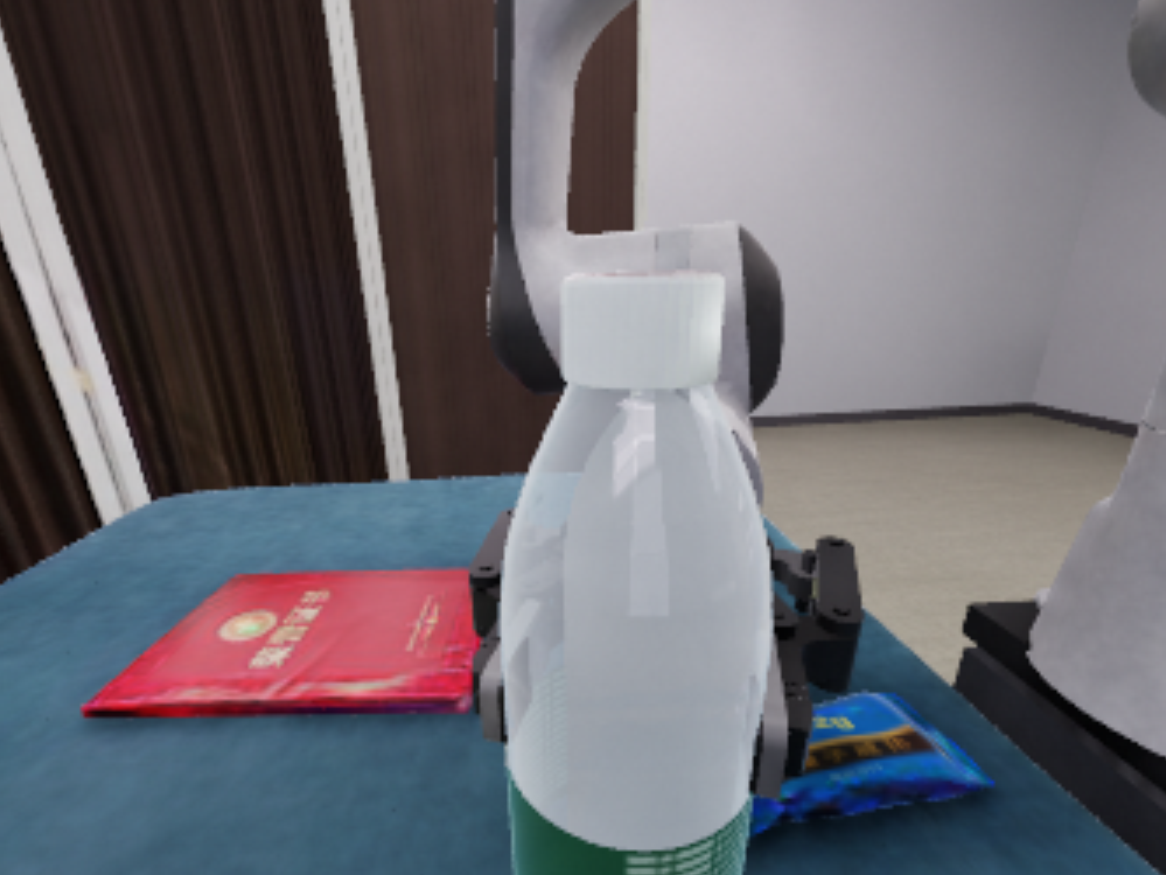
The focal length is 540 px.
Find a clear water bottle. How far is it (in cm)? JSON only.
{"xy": [614, 579], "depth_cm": 9.4}
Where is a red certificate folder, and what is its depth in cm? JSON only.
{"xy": [428, 645], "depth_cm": 35.0}
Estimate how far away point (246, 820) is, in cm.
24.6
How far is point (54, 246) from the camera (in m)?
0.555
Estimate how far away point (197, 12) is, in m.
0.664
